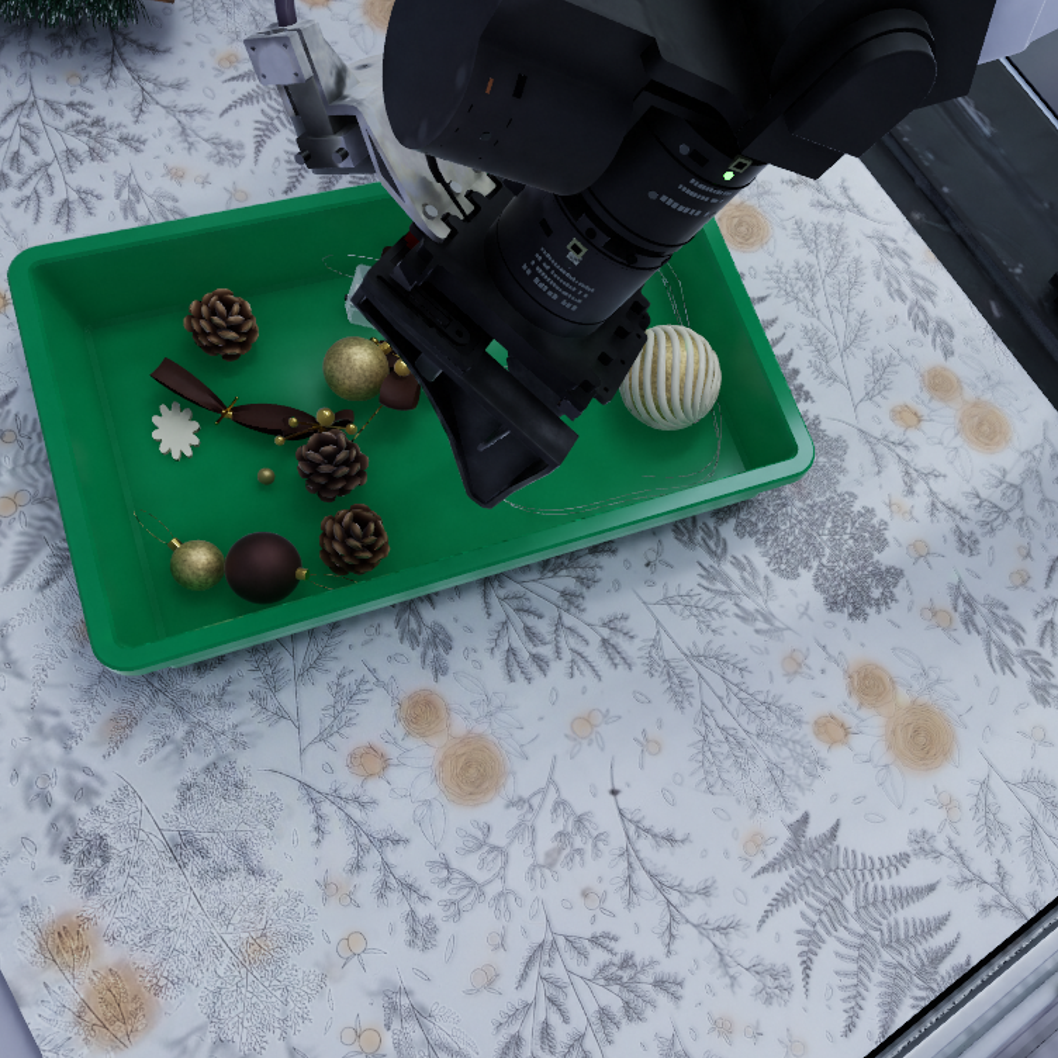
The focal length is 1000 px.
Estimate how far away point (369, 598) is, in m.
0.509
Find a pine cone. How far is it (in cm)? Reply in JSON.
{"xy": [359, 531], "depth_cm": 54.1}
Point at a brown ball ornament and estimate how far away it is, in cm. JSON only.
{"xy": [270, 578], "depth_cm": 53.0}
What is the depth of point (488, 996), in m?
0.518
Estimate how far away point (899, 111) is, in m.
0.286
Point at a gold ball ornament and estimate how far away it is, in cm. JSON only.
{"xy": [352, 365], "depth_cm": 57.4}
